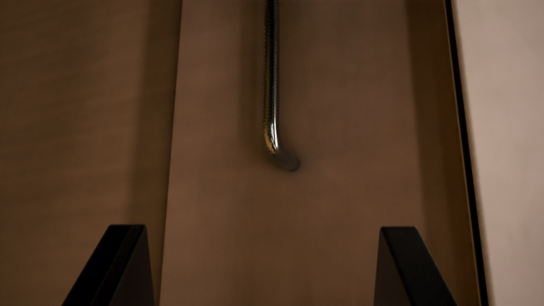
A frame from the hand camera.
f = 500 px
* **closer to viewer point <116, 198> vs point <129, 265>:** point <129, 265>
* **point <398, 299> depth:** 84 mm
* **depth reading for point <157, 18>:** 333 mm
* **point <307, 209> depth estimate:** 241 mm
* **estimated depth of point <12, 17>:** 401 mm
